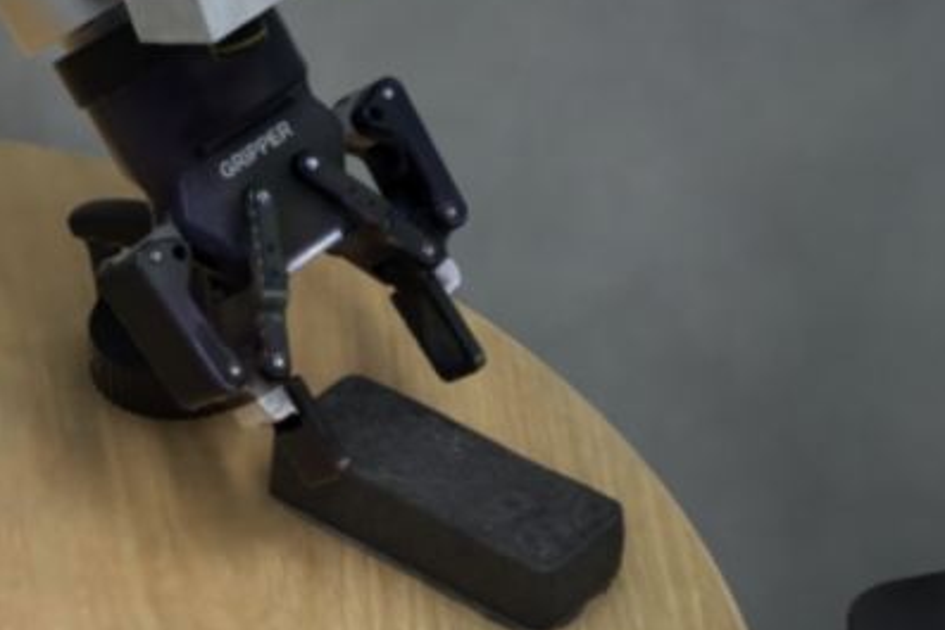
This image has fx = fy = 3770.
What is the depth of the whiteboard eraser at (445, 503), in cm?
136.9
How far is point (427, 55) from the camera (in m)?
1.671
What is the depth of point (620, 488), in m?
1.350
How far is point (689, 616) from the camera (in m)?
1.295
